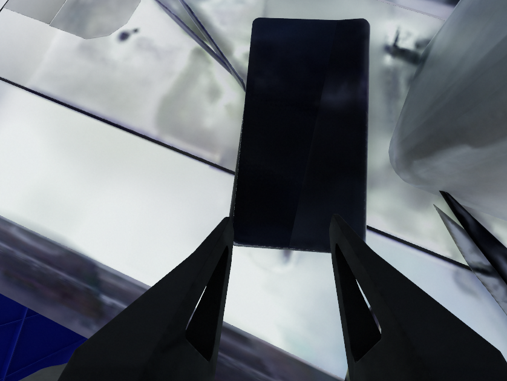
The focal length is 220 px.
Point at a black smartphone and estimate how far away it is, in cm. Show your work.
Pixel: (297, 132)
Opposite edges: (240, 133), (368, 136)
Size in the image = sqrt((368 - 240)**2 + (136 - 133)**2) = 128 px
True size ~ 8.5 cm
Depth = focal length * true size / size in the image = 220 * 8.5 / 128 = 14.6 cm
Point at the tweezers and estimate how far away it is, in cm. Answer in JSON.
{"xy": [223, 60], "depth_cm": 16.6}
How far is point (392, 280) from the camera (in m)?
0.07
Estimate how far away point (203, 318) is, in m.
0.10
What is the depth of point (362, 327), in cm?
9.6
